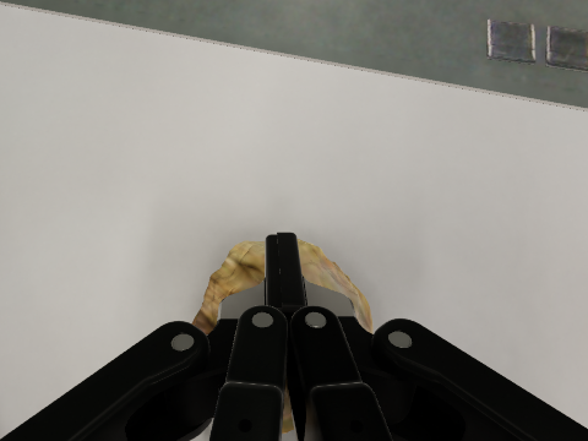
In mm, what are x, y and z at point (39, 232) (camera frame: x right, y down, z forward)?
(-122, 6, 200)

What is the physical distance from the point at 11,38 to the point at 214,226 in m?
0.15

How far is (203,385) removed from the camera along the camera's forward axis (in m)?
0.10

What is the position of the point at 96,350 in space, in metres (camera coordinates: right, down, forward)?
(-0.090, 0.059, 0.191)

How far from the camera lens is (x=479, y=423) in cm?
8.7

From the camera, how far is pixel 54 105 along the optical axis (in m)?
0.21

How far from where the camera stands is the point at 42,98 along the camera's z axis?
0.706 feet

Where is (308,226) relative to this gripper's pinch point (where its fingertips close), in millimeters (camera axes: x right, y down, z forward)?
(11, -9, 65)

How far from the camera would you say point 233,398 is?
0.08 m

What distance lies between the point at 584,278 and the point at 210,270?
0.18 metres

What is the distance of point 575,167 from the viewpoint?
23.1 cm

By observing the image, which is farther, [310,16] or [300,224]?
[310,16]

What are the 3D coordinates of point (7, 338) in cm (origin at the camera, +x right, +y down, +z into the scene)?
(-13.0, 5.4, 18.8)

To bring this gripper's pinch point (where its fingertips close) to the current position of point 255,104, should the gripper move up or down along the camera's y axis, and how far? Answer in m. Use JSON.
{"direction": "up", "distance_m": 0.072}

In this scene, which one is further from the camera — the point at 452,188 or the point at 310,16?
the point at 310,16

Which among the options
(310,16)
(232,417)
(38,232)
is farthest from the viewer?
(310,16)

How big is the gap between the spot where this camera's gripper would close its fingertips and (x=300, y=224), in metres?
0.07

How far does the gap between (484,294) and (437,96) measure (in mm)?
103

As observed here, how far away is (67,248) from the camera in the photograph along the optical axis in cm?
20.0

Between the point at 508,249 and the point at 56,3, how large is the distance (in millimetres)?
1231

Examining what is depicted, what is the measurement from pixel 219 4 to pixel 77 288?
107.3 centimetres

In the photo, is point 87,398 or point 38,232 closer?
point 87,398

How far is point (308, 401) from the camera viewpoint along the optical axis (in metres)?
0.09

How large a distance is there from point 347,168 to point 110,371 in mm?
159

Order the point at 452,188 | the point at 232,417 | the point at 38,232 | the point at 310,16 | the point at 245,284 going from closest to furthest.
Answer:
the point at 232,417 → the point at 245,284 → the point at 38,232 → the point at 452,188 → the point at 310,16

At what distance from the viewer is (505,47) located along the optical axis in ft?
3.69

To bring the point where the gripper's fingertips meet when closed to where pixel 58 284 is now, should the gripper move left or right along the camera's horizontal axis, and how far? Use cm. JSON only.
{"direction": "left", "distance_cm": 10.5}
